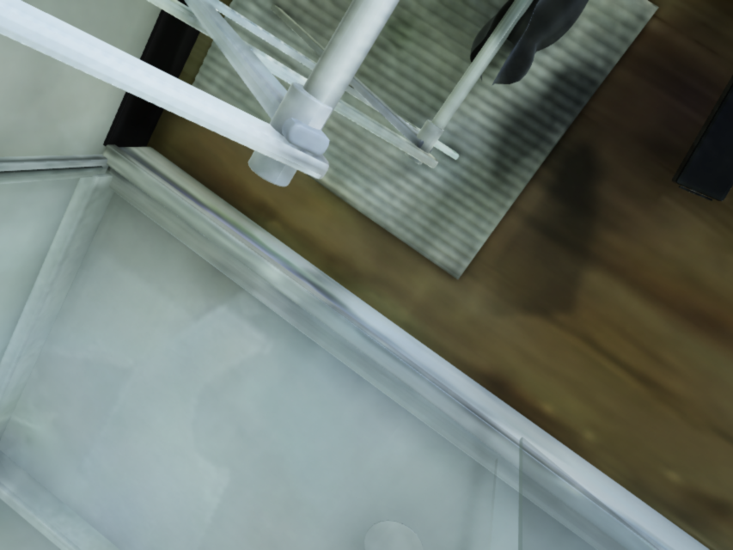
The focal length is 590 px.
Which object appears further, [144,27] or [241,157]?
[241,157]

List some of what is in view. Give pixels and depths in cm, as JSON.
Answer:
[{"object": "drying rack", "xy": [272, 162], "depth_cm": 24.0}, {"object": "dark garment", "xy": [548, 30], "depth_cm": 69.0}]

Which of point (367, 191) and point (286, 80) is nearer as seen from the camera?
point (286, 80)

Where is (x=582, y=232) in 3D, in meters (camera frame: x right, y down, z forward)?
(0.321, -0.063, 0.887)

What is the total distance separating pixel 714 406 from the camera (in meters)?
0.894

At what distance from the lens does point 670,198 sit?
0.847 meters

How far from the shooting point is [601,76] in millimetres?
826

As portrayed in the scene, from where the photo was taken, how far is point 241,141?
22.2 centimetres

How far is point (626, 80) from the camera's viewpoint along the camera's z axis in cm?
82.9

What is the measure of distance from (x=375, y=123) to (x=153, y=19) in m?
0.529

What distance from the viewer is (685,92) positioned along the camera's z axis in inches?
32.08

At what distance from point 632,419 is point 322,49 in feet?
2.360

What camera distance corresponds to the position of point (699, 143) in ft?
2.402

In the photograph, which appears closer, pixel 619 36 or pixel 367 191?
pixel 619 36

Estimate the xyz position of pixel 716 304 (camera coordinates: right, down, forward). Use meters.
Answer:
(0.502, 0.043, 0.863)

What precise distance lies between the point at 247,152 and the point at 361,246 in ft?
0.827

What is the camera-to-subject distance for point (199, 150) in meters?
1.013

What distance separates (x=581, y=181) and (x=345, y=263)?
38.7 centimetres
